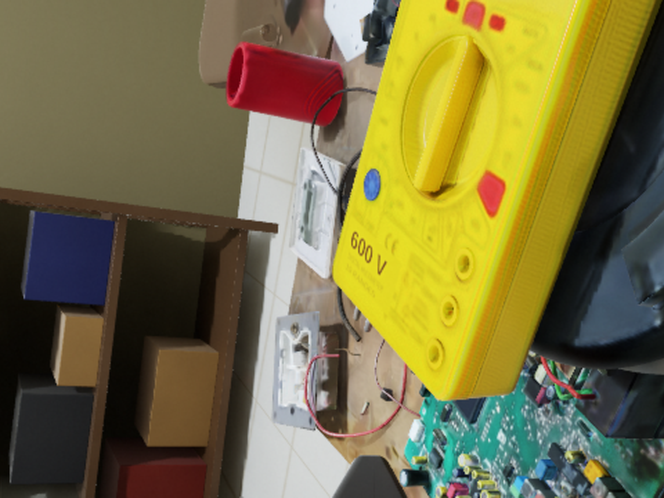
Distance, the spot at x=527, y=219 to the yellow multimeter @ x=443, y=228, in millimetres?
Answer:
26 millimetres
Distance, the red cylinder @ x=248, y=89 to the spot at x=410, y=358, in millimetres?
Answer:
427 millimetres
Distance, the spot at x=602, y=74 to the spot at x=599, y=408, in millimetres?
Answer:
138 millimetres
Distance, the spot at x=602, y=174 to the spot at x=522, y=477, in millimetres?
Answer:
214 millimetres
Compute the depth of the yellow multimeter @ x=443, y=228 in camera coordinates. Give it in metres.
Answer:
0.20 metres
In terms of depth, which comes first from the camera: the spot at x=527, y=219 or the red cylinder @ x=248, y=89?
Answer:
The spot at x=527, y=219
